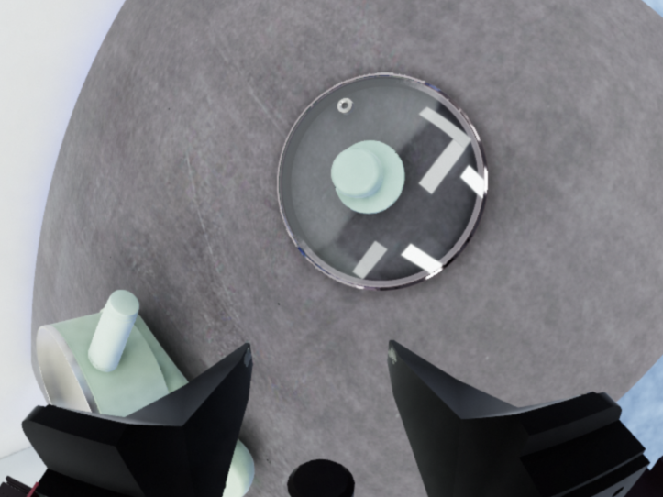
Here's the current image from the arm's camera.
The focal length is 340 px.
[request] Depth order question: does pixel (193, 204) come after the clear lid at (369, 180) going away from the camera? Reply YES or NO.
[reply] YES.
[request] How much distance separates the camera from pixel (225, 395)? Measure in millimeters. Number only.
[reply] 92
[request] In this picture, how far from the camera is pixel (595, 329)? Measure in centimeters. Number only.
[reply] 17.9
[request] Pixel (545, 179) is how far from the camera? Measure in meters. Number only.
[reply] 0.189
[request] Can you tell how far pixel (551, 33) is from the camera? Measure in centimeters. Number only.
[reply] 17.1
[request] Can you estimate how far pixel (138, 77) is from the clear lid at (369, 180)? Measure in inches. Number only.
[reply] 14.5
